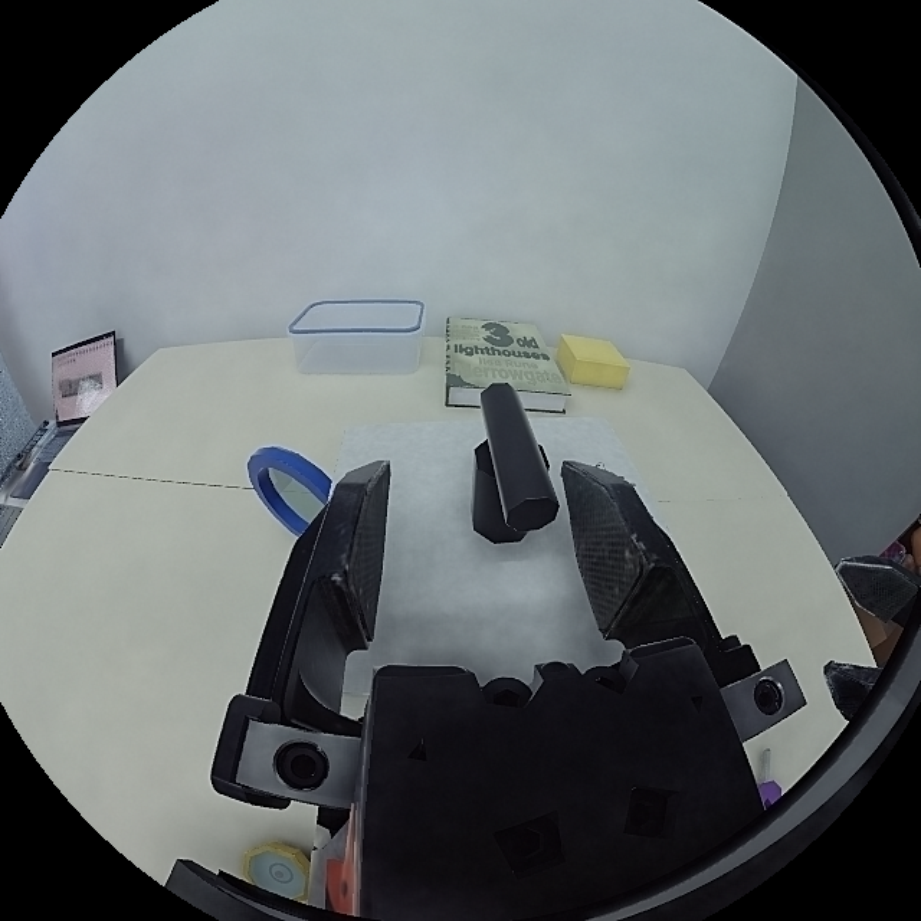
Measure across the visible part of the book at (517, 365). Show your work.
Real size ≈ 16.4 cm
Opposite edges: (446, 361), (558, 368)
Apparent size = sqrt((558 - 446)^2 + (368 - 361)^2) = 112 px
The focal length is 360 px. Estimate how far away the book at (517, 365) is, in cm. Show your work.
Distance = focal length * real size / apparent size = 360 * 16.4 / 112 = 52.7 cm
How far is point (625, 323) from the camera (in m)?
0.642
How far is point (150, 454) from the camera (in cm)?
35.2
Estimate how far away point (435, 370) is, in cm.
53.3
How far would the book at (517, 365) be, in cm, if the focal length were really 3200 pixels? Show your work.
Distance = focal length * real size / apparent size = 3200 * 16.4 / 112 = 468.6 cm
